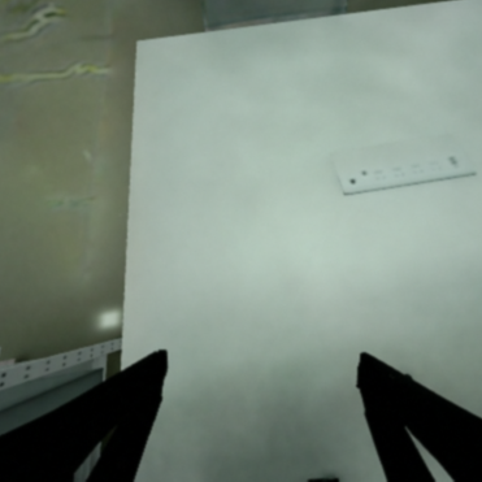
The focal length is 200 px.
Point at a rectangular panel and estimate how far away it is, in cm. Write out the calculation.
Location: (415, 160)
Edge pixels: (336, 173), (464, 153)
Span in the image = √((464 − 336)² + (173 − 153)²) = 130 px
True span ≈ 29.6 cm
Distance from the camera = focal length × true span ÷ span in the image = 200 × 29.6 ÷ 130 = 45.5 cm
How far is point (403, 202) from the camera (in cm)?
41.3
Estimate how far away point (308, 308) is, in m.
0.35
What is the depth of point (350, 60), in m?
0.56
